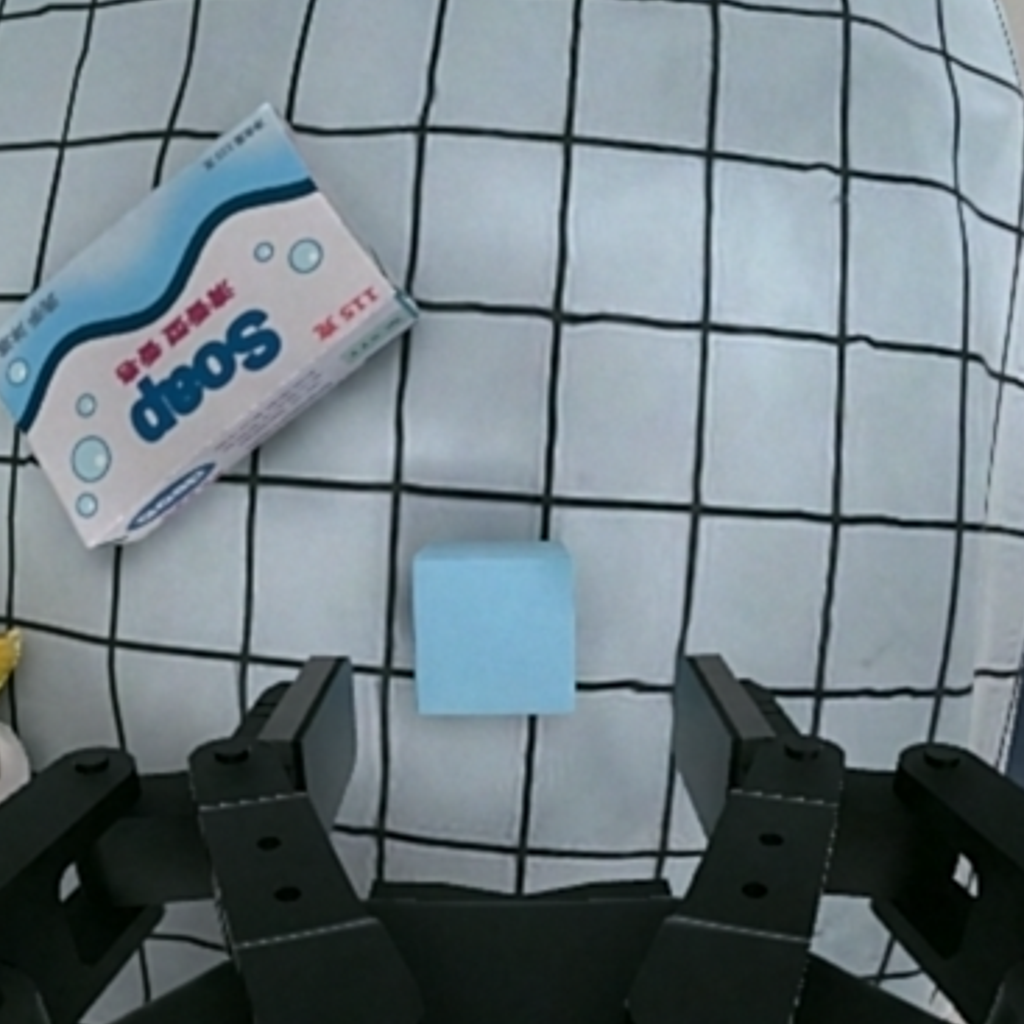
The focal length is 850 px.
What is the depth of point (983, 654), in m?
0.25
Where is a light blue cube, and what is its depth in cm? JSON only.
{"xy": [489, 598], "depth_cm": 18.3}
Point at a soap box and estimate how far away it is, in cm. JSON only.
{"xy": [154, 369], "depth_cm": 18.3}
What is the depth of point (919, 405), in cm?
21.7
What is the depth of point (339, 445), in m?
0.22
